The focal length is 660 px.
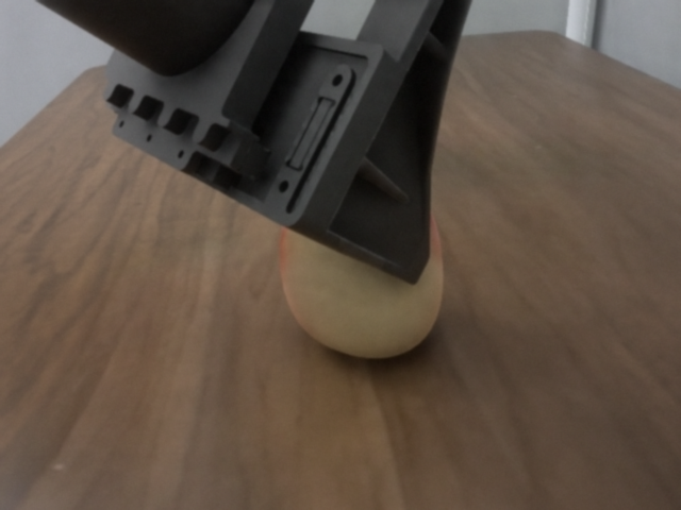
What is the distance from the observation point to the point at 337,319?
0.816ft

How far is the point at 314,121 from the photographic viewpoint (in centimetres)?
16.6

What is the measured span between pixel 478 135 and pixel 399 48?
356 mm

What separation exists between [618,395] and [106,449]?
0.187 m

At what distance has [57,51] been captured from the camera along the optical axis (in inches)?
32.38

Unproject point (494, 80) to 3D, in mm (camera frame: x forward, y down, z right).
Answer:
(647, -173, 152)

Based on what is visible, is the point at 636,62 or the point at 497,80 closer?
the point at 497,80

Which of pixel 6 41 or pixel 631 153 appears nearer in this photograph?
pixel 631 153

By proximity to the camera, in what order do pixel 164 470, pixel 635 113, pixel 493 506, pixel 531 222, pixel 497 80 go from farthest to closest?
pixel 497 80 → pixel 635 113 → pixel 531 222 → pixel 164 470 → pixel 493 506

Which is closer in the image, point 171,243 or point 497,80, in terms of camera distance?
point 171,243

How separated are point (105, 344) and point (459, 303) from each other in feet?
0.526

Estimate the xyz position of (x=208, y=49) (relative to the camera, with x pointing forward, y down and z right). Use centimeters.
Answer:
(17.2, -5.4, -3.5)

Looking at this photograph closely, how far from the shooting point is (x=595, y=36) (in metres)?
0.906

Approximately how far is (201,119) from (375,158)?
0.053 meters

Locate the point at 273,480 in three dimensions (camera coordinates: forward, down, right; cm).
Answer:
(21.7, 7.5, -2.2)

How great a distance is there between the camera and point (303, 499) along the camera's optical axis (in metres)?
0.209

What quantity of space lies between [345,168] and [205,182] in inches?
1.98

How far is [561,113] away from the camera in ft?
1.778

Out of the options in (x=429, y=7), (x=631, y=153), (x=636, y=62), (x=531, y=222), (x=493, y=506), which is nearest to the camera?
(x=429, y=7)

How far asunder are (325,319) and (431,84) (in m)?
0.103

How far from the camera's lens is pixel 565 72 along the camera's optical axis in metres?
0.655

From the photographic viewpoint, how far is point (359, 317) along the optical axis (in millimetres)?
245

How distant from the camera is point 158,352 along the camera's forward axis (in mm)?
283
